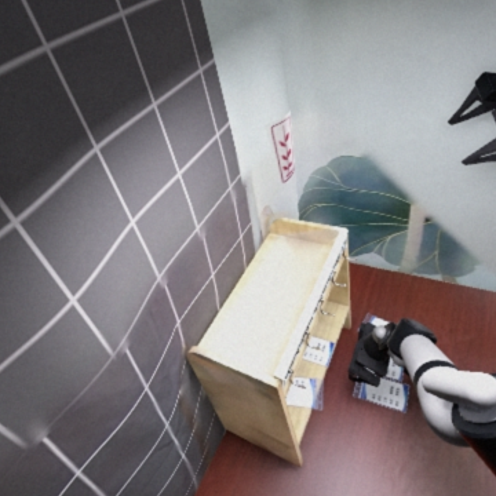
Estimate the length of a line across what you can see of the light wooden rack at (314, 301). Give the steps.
Actual size ≈ 51.4 cm
Edge pixels: (236, 433), (310, 221)
Size in the image = √((310 - 236)² + (433 - 221)²) = 225 px
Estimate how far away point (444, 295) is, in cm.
106.6
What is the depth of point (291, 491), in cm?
79.0
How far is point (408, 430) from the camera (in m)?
0.83
